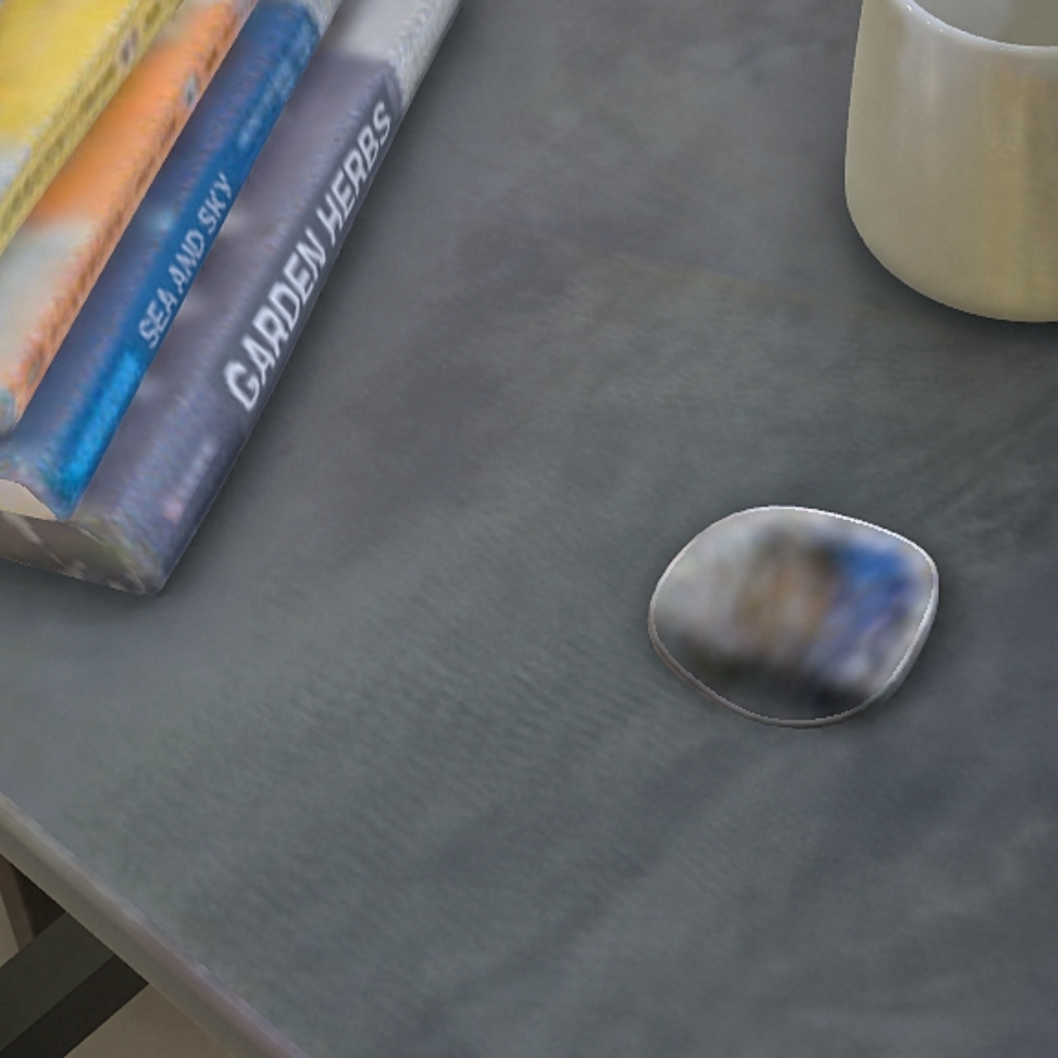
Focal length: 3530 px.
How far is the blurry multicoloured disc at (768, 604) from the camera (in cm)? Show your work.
Physical span: about 6.3 cm
Opposite edges: (670, 565), (914, 663)
Apparent span = sqrt((914 - 670)^2 + (663 - 565)^2) = 263 px
Depth = focal length * physical span / apparent span = 3530 * 6.3 / 263 = 84.6 cm
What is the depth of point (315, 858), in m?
0.799
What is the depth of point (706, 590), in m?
0.833
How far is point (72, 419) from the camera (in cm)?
83.8
